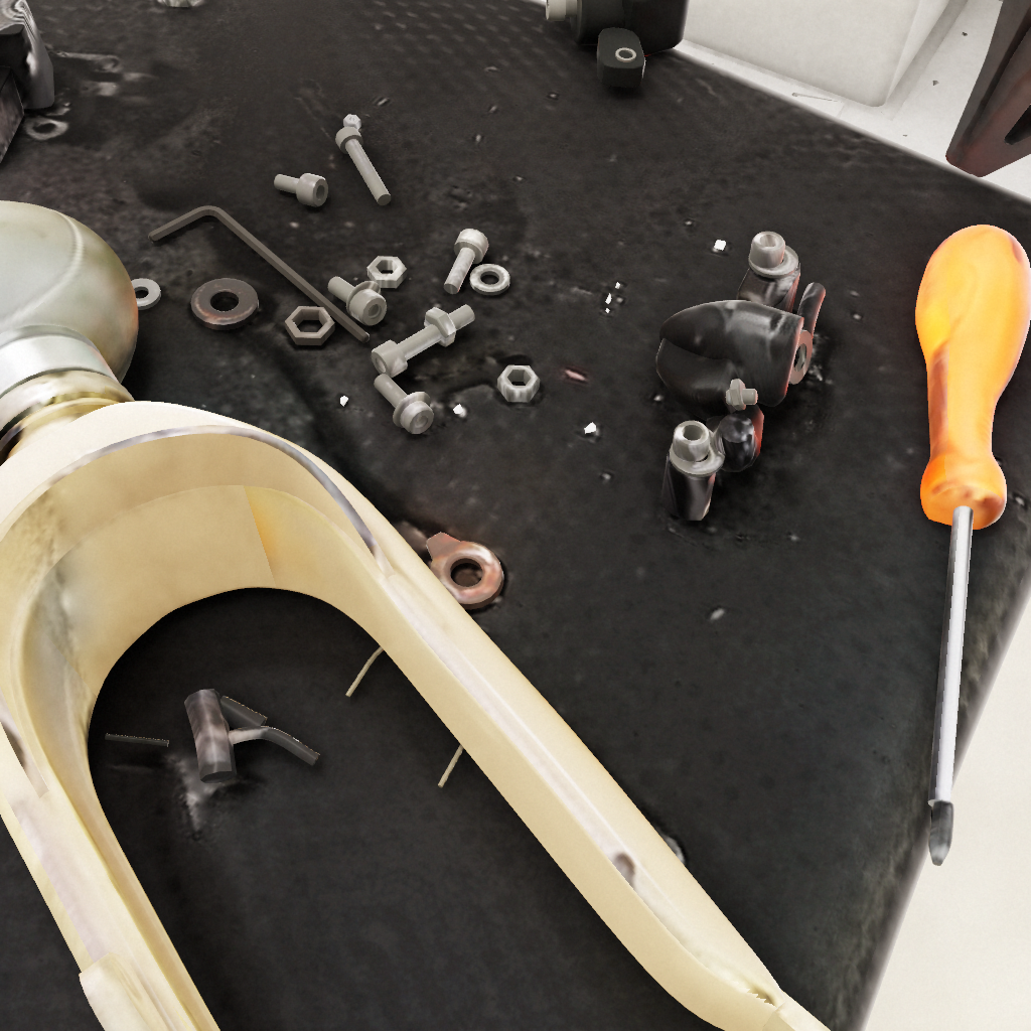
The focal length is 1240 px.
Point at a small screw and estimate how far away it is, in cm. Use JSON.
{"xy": [375, 308], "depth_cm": 36.8}
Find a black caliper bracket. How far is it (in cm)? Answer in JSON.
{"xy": [752, 352], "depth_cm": 33.1}
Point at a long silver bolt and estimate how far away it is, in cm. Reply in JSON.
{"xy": [439, 327], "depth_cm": 35.9}
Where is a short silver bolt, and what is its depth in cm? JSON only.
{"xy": [467, 253], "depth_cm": 38.1}
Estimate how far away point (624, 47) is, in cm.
43.6
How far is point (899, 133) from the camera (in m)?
0.789
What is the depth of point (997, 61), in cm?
37.3
